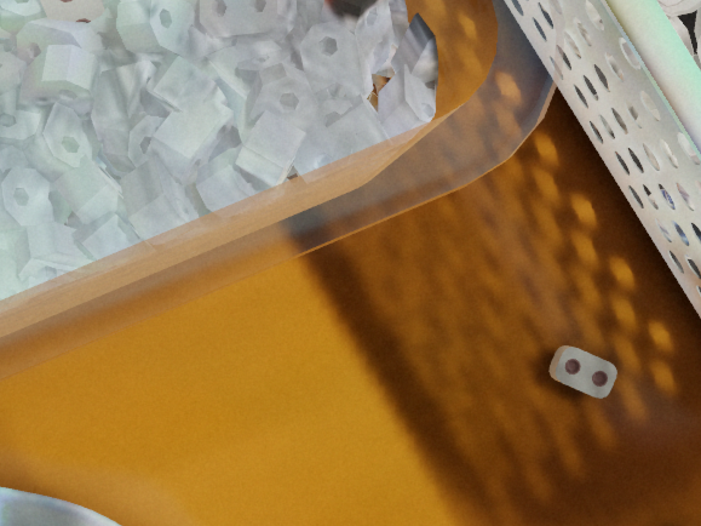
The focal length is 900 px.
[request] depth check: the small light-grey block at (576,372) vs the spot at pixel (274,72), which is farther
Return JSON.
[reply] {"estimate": "small light-grey block at (576,372)"}
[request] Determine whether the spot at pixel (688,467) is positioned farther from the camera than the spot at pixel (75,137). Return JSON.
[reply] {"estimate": true}
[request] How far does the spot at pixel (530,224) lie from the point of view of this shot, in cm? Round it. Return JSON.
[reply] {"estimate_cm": 26}
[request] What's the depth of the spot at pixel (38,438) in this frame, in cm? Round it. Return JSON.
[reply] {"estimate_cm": 26}
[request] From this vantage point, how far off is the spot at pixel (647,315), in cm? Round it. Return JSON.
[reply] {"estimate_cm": 26}
